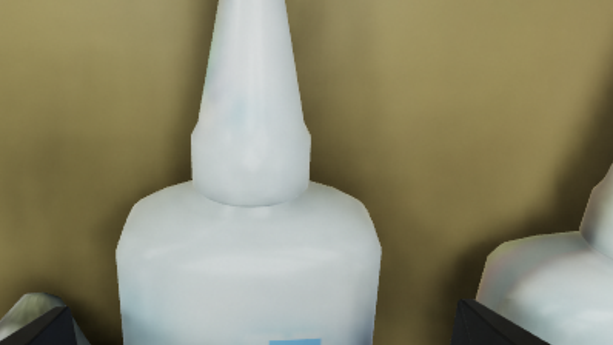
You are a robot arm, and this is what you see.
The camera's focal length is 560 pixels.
> For this image, determine the depth of the surface at (23, 147). Use a full sentence.
The z-distance from the camera to the surface at (23, 147) is 13.2 centimeters.
> how much do we shift the wrist sideways to center the fingers on the surface at (23, 147)
Use a full sentence.
The left/right gap between the gripper fingers and the surface at (23, 147) measures 5.7 centimeters left.
> Tell me the up/down offset of the surface at (23, 147) relative to the end effector's line of sight in the wrist image. Use a full sentence.
According to the wrist camera, the surface at (23, 147) sits relative to the claw's center line at 2.6 centimeters up.
